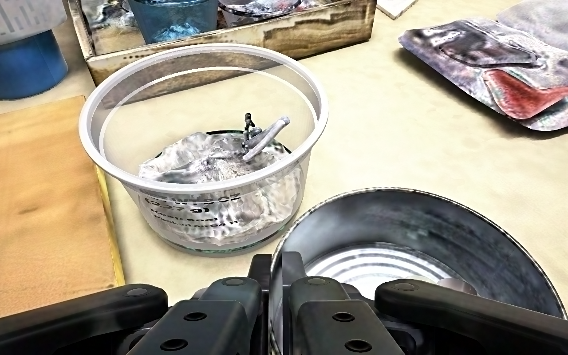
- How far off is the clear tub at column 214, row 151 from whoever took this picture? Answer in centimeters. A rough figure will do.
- 22 centimetres
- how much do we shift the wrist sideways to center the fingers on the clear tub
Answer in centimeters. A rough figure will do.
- left 4 centimetres
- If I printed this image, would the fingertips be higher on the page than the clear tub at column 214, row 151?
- no
